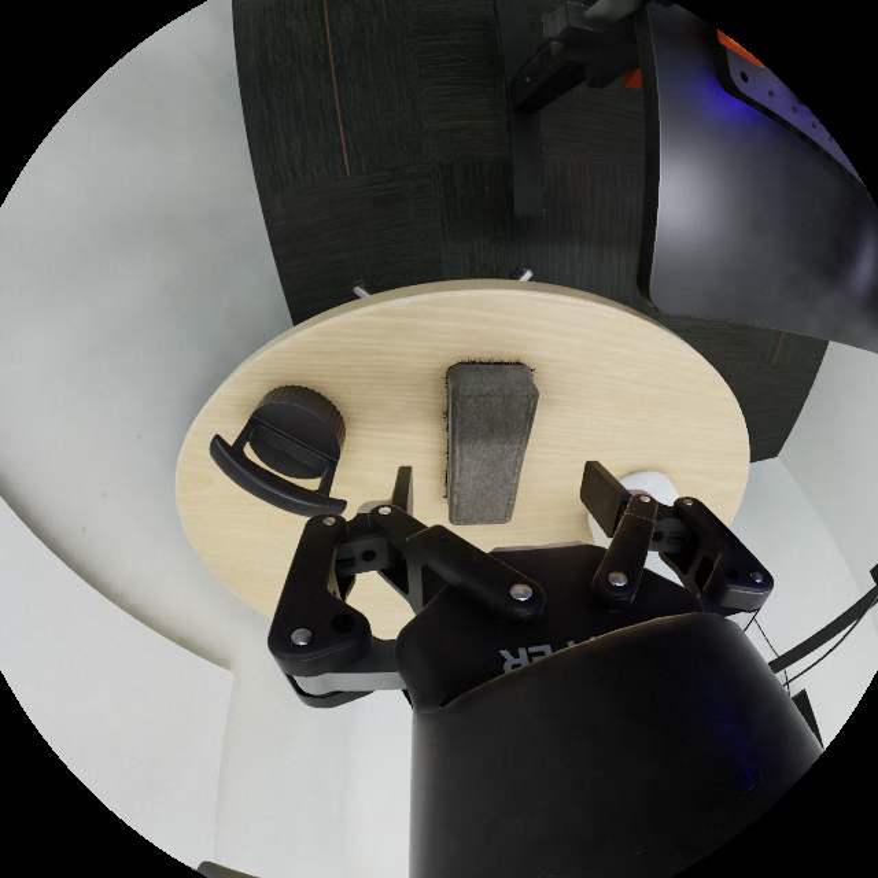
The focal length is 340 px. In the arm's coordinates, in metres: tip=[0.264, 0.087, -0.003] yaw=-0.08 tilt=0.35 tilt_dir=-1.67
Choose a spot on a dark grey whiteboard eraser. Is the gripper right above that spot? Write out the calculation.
Dark grey whiteboard eraser: at (483, 453)
Where the gripper would land: (489, 428)
Gap right in the image: about -0.001 m
Gap up in the image: about -0.020 m
Image right, in the arm's axes = (cos(yaw), sin(yaw)) = (cos(-0.08), sin(-0.08)) = (0.997, -0.080)
Image up, in the arm's axes = (-sin(yaw), cos(yaw)) = (0.080, 0.997)
Move = gap right * image right + gap up * image up = -0.001 * (0.997, -0.080) + (-0.020) * (0.080, 0.997) = (-0.003, -0.020) m
Target = tip + move = (0.264, 0.087) + (-0.003, -0.020) = (0.261, 0.067) m
Length of the move = sqrt((-0.003)^2 + (-0.020)^2) = 0.02022 m
Lined up (within 0.02 m)? 0.02022 >= 0.02, so no
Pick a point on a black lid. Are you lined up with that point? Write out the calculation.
Black lid: at (313, 436)
Where the gripper would land: (489, 428)
Gap right in the image: about -0.109 m
Gap up in the image: about -0.011 m
Image right, in the arm's axes = (cos(yaw), sin(yaw)) = (cos(-0.08), sin(-0.08)) = (0.997, -0.080)
Image up, in the arm's axes = (-sin(yaw), cos(yaw)) = (0.080, 0.997)
Move = gap right * image right + gap up * image up = -0.109 * (0.997, -0.080) + (-0.011) * (0.080, 0.997) = (-0.110, -0.002) m
Target = tip + move = (0.264, 0.087) + (-0.110, -0.002) = (0.154, 0.085) m
Length of the move = sqrt((-0.110)^2 + (-0.002)^2) = 0.110 m
Lined up (within 0.02 m)? 0.110 >= 0.02, so no
